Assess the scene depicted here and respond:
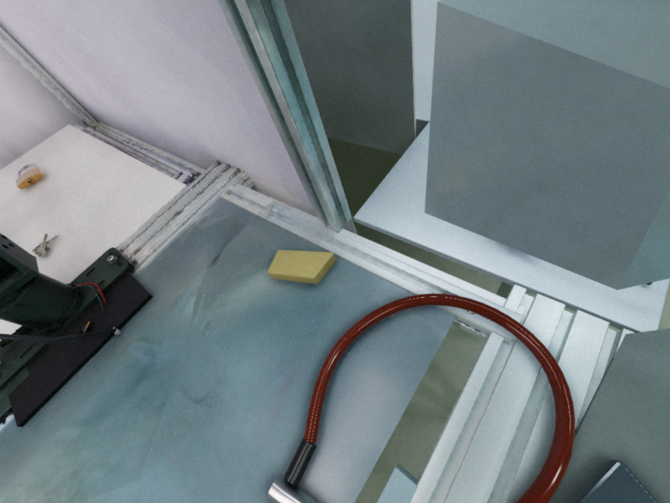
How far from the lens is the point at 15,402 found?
1.065 feet

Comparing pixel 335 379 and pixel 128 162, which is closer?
pixel 335 379

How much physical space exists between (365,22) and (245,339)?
0.420 m

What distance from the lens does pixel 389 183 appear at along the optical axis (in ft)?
1.238

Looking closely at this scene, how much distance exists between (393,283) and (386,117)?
30.6 cm

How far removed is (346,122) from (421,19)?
0.348 meters

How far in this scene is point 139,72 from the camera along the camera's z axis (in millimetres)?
430

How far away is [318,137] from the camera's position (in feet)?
0.851

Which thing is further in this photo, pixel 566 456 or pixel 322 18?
pixel 322 18

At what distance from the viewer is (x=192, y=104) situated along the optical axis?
1.324ft

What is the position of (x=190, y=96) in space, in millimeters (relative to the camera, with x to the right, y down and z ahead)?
(-198, -213, 386)

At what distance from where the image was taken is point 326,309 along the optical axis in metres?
0.295

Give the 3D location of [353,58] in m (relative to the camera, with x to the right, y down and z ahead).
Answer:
(0.027, -0.286, 0.418)

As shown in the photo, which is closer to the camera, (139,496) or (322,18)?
(139,496)

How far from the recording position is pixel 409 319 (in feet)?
0.880

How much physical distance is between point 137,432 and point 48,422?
0.123m

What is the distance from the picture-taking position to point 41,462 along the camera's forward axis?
0.928 feet
